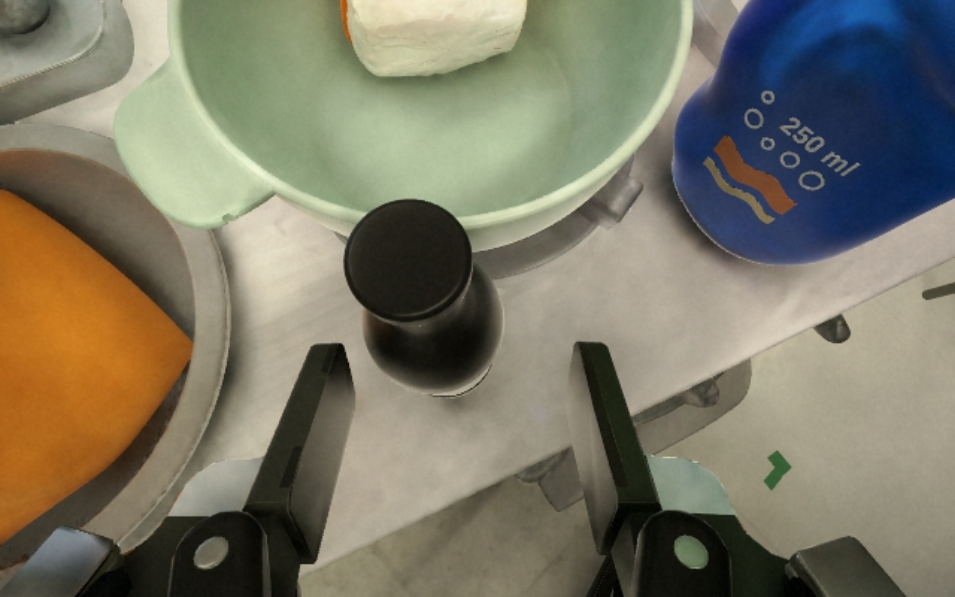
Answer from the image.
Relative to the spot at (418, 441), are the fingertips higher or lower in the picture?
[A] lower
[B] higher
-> [B] higher
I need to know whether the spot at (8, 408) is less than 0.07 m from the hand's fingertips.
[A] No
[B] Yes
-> [A] No
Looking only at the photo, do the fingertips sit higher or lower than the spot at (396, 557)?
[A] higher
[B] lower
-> [A] higher
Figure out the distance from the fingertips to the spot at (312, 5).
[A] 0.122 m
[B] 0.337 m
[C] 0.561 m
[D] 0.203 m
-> [A] 0.122 m
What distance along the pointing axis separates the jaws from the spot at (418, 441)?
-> 0.017 m
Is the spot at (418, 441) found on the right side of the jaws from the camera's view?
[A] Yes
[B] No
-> [B] No
